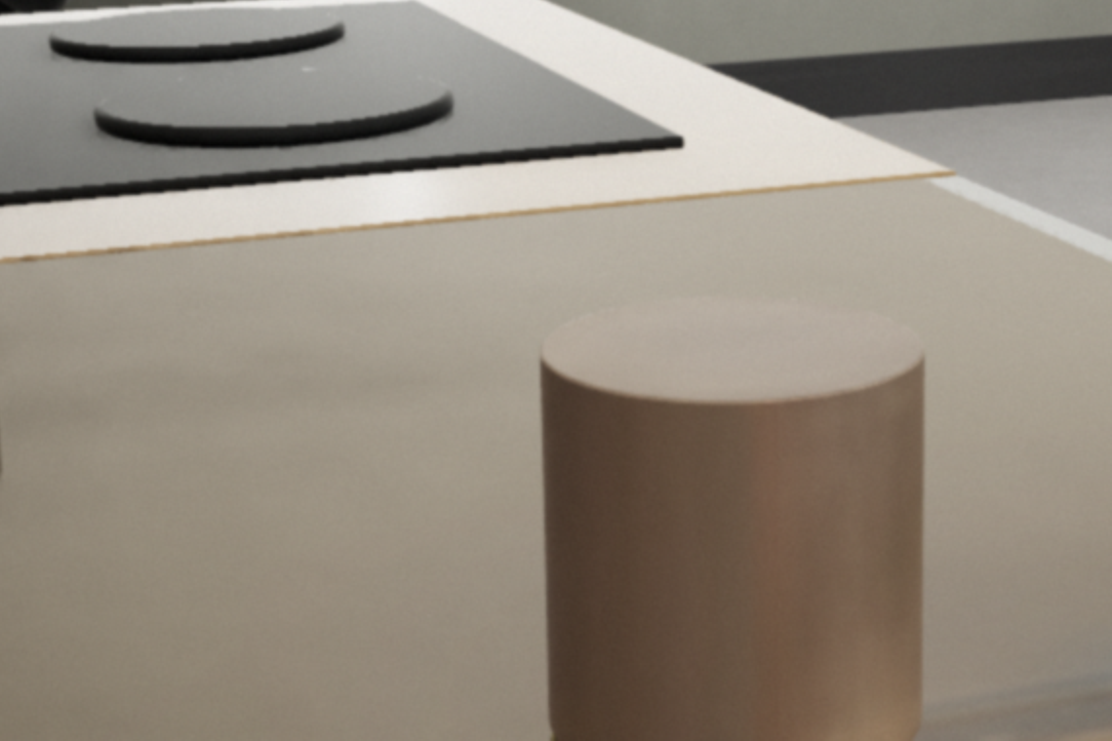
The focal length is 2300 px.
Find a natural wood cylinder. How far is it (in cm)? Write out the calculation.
Location: (734, 568)
Edge pixels: (544, 518), (922, 518)
Size in pixels = 922 - 544 = 378 px
Physical size ≈ 2.7 cm
Distance from the camera = focal length × physical size / size in pixels = 2300 × 2.7 / 378 = 16.4 cm
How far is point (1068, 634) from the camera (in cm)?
26.3
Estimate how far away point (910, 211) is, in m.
0.477
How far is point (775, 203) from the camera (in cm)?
48.7
